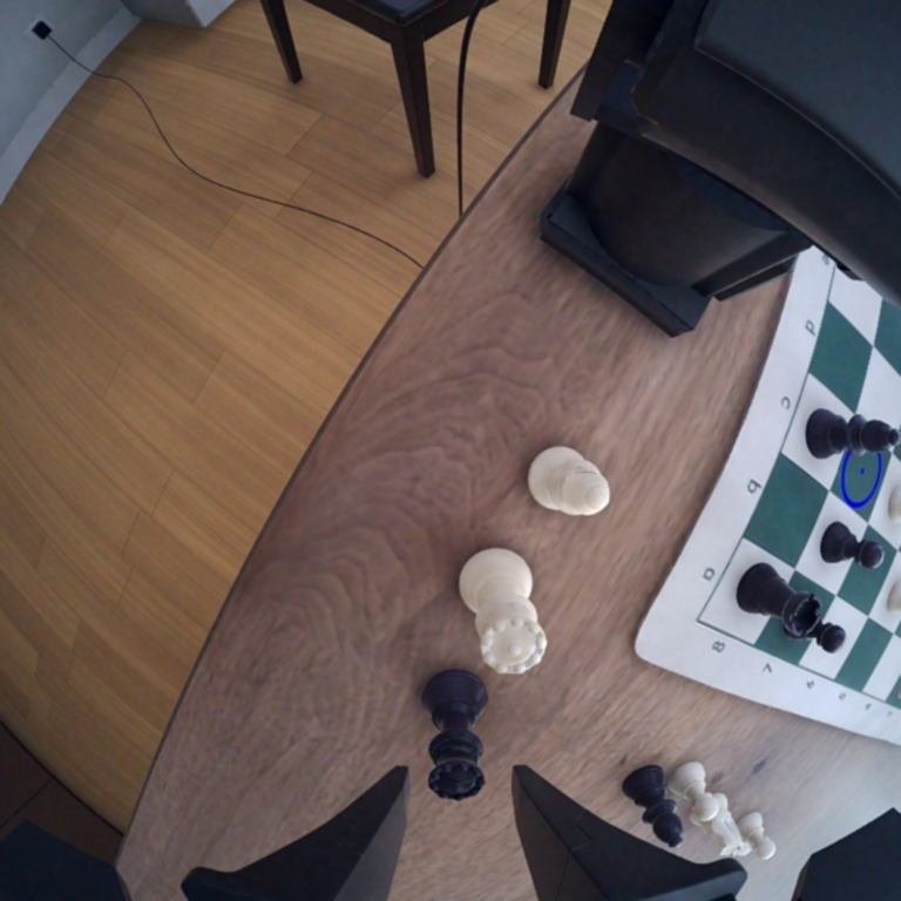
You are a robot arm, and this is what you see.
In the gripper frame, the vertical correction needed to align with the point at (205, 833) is 122 millimeters down.
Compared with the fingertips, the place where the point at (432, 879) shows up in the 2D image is lower.
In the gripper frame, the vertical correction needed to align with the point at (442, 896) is 156 millimeters down.
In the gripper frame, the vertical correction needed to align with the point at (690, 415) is 109 millimeters up.
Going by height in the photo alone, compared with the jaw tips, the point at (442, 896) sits lower.
